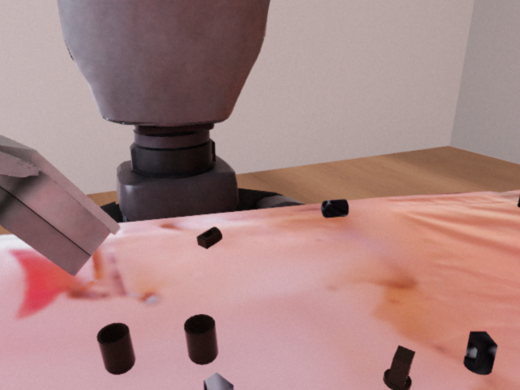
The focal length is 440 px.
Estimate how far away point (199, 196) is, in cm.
46.7
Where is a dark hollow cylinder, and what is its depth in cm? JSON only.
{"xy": [200, 324], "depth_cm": 21.4}
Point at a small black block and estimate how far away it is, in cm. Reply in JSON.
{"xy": [482, 342], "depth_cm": 19.6}
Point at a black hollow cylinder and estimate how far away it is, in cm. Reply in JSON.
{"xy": [114, 344], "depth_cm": 19.5}
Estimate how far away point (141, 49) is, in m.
0.38
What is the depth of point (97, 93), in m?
0.41
